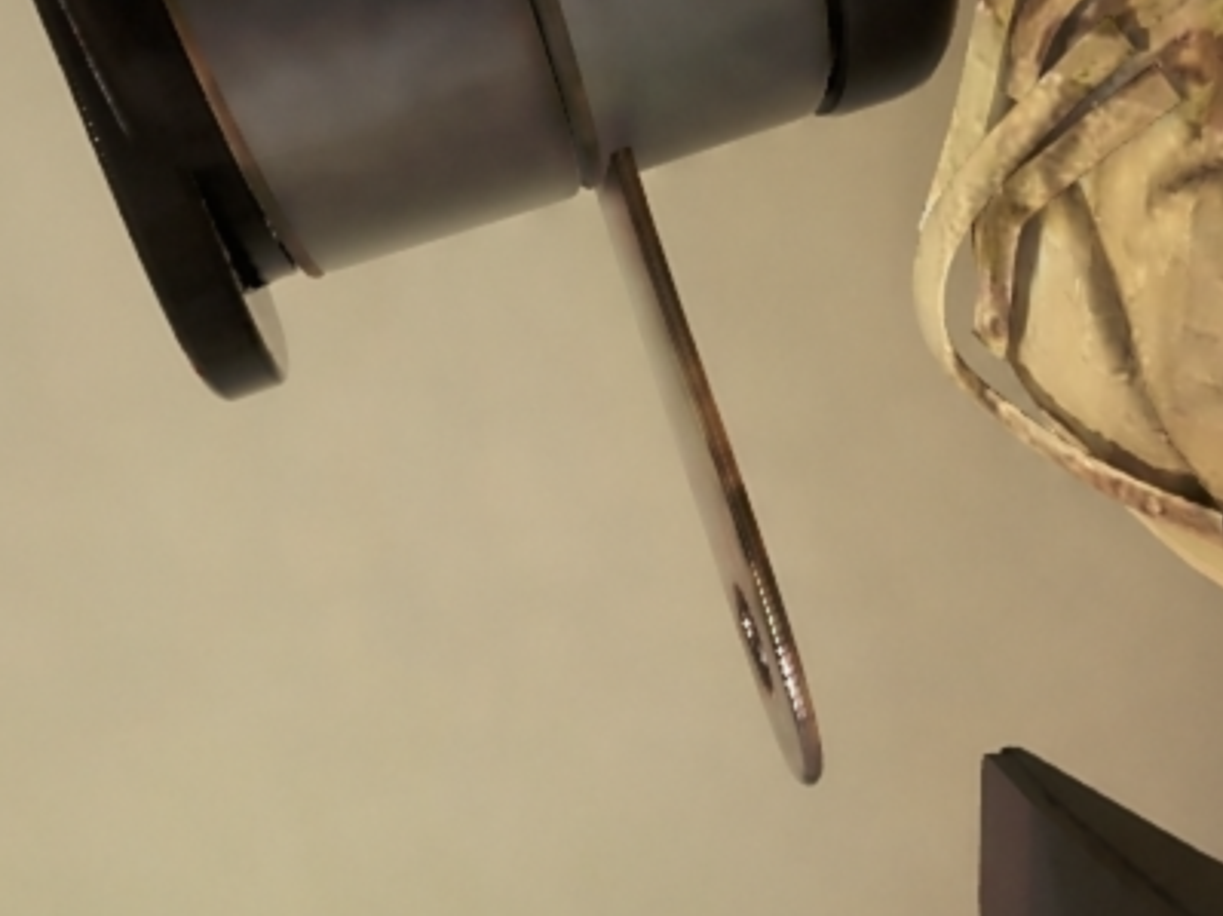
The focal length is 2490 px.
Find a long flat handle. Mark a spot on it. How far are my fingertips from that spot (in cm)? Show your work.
Where the fingertips would meet: at (439, 839), depth ≈ 16.6 cm
Long flat handle: at (626, 240), depth ≈ 21.3 cm
Forward = object depth − fingertip depth = 21.3 − 16.6 = 4.7 cm
Right of the fingertips ≈ 1.6 cm
Down from the fingertips ≈ -4.3 cm
Straight-line distance = √(forward² + right² + down²) = √(4.7² + 1.6² + (-4.3)²) = 6.6 cm
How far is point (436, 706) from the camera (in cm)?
93.4
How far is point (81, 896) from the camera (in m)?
0.94
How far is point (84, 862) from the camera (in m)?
0.94
